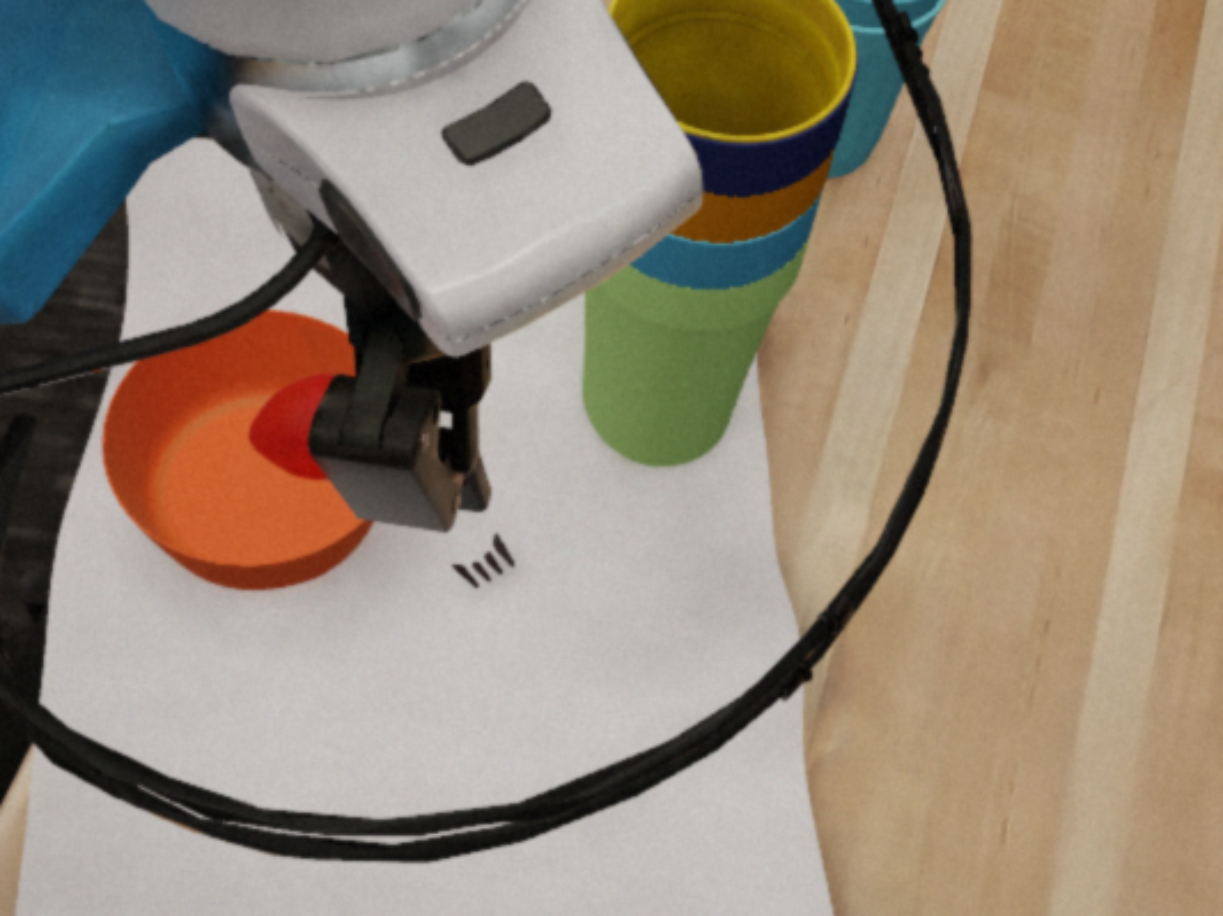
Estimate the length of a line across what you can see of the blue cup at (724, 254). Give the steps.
Real size ≈ 6.3 cm
Edges: (649, 275), (812, 231)
Size in pixels = sqrt((812 - 649)^2 + (275 - 231)^2) = 169 px
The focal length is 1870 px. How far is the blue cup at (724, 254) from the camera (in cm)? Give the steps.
Distance = focal length * real size / size in pixels = 1870 * 6.3 / 169 = 69.7 cm
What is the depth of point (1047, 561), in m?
0.810
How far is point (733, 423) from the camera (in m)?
0.827
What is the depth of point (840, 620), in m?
0.420
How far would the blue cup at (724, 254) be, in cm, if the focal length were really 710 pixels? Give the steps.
Distance = focal length * real size / size in pixels = 710 * 6.3 / 169 = 26.5 cm
